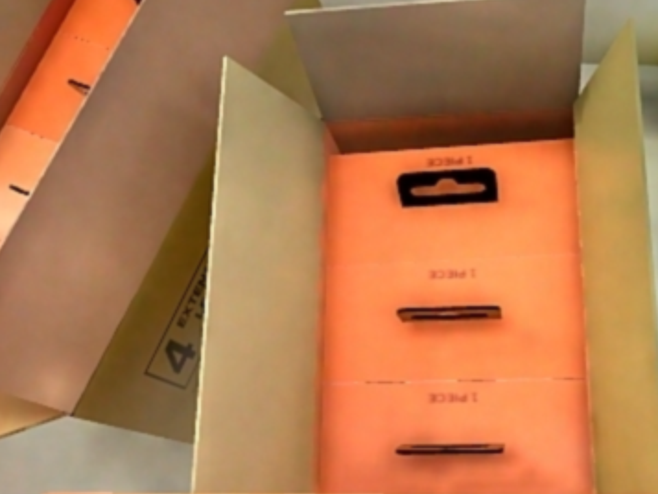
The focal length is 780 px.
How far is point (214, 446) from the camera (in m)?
0.266
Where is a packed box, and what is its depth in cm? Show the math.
Pixel: (421, 314)
Edge pixels: (324, 322), (583, 316)
Apparent size = √((583 − 324)² + (322 − 316)²) = 259 px
Physical size ≈ 10.8 cm
Depth = focal length × physical size / apparent size = 780 × 10.8 / 259 = 32.5 cm
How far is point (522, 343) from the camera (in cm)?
32.0
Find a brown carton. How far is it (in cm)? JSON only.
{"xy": [485, 41], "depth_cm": 29.8}
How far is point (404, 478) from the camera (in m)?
0.313
